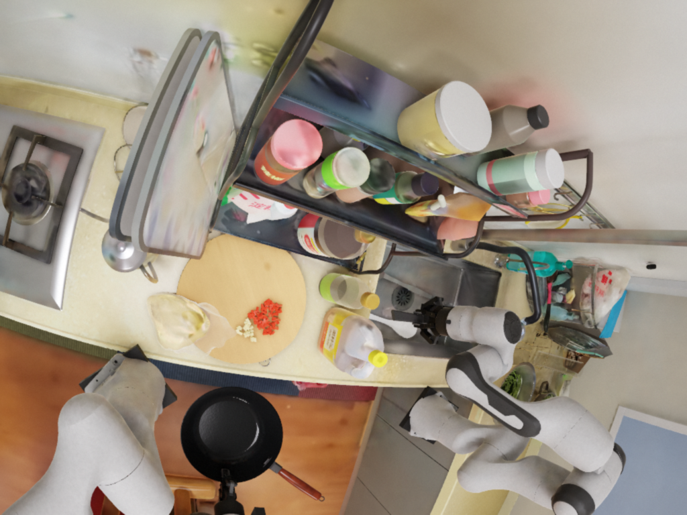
Q: Depth estimate for the grey panels located at (384, 463), please.
Options: 85 cm | 43 cm | 22 cm | 167 cm
A: 167 cm
Q: Find the depth of the big cutting board located at (158, 212).
Options: 34 cm | 16 cm | 23 cm
A: 34 cm
Q: Tell me the distance from the viewpoint to the spot at pixel (219, 377).
Options: 71 cm | 155 cm
A: 155 cm
Q: Depth estimate for the black frying pan located at (243, 427), please.
Options: 84 cm | 118 cm
A: 84 cm
